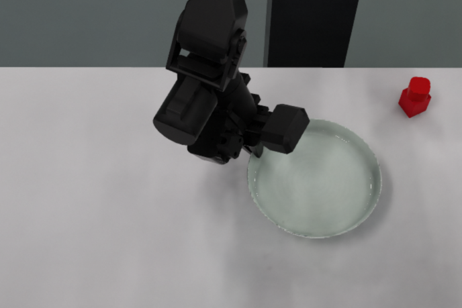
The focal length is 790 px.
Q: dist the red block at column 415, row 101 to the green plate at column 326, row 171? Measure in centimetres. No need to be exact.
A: 18
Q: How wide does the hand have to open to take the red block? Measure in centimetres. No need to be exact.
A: 4
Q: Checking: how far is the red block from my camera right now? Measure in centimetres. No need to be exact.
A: 116
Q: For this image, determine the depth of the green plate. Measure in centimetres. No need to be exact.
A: 110
